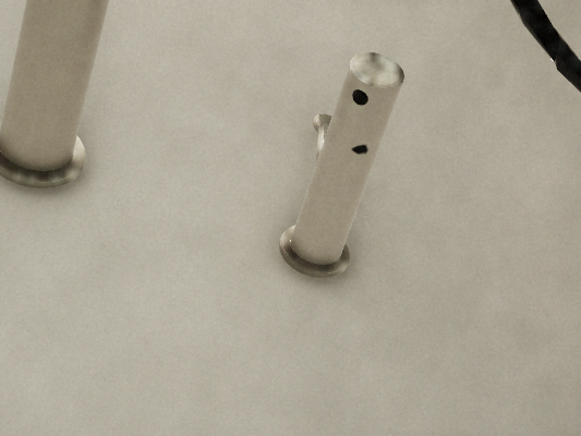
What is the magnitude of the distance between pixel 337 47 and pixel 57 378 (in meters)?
0.166

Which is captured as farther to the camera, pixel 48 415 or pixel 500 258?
pixel 500 258

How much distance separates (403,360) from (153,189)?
0.082 m

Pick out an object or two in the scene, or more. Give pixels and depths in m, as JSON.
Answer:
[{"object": "metal pin", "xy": [349, 165], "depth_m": 0.542}]

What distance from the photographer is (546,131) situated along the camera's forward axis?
635mm

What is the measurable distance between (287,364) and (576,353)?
80mm

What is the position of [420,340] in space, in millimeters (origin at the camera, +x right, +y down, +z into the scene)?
(33, 31, 558)

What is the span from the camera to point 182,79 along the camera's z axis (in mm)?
612

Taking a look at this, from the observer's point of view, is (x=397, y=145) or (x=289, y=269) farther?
(x=397, y=145)

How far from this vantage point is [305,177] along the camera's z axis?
1.948 feet

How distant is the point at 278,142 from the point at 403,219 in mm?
42

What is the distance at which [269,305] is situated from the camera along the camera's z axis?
0.554m

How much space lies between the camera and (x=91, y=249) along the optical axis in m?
0.553

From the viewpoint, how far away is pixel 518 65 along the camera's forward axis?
655 mm

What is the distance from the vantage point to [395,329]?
55.8 cm

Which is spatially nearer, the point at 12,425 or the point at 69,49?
the point at 12,425

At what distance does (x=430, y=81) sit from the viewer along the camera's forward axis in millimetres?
639

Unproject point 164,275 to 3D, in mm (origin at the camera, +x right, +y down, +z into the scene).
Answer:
(-32, 14, 552)
